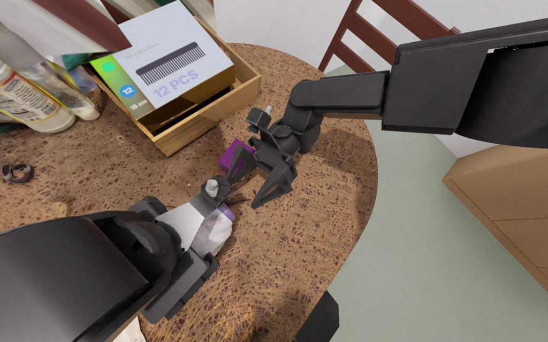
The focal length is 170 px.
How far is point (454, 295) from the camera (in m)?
1.25
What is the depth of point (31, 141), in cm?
39.2
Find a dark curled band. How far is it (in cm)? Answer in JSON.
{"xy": [28, 168], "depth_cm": 36.5}
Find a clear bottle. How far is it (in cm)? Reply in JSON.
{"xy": [20, 59], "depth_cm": 28.3}
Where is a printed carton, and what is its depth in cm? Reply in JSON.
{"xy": [171, 35], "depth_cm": 40.2}
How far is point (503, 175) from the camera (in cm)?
124.3
